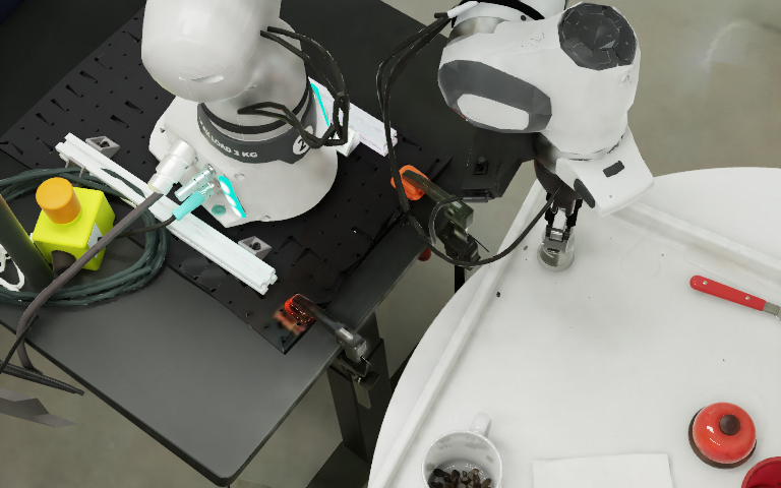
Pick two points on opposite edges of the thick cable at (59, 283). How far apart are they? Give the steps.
True size: about 12.3 cm
Endpoints: (17, 328), (94, 246)
Size in the image = sqrt((94 - 17)^2 + (328 - 246)^2) = 112 px
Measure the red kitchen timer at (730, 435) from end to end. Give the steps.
True size: about 7.1 cm
Endpoints: (687, 435), (756, 435)
Size in the image = 756 - 687 = 69 px
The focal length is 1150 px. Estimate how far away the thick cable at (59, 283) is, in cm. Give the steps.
Distance from the camera = focal length * true size / size in the image = 1150 * 12.3 / 112 = 126.3 cm
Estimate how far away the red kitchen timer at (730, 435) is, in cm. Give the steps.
Distance from the camera = focal length * true size / size in the image = 1150 * 7.1 / 69 = 118.3 cm
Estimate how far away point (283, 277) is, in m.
1.283
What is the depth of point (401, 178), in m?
1.266
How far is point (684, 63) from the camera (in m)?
2.365
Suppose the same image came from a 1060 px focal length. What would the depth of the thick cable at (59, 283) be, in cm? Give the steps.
Distance from the camera = focal length * true size / size in the image = 1060 * 12.3 / 112 = 116.4 cm
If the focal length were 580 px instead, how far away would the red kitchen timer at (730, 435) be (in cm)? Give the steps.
Distance from the camera = focal length * true size / size in the image = 580 * 7.1 / 69 = 59.7 cm
